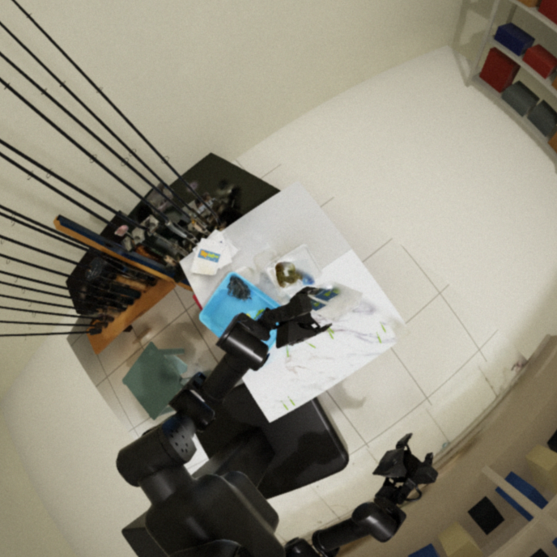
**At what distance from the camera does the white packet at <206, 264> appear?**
1119 mm

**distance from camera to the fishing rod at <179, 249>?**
1103 mm

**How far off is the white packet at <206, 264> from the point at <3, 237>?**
770 mm

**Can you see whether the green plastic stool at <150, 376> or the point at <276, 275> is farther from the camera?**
The green plastic stool at <150, 376>

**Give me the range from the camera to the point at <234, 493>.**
448 mm

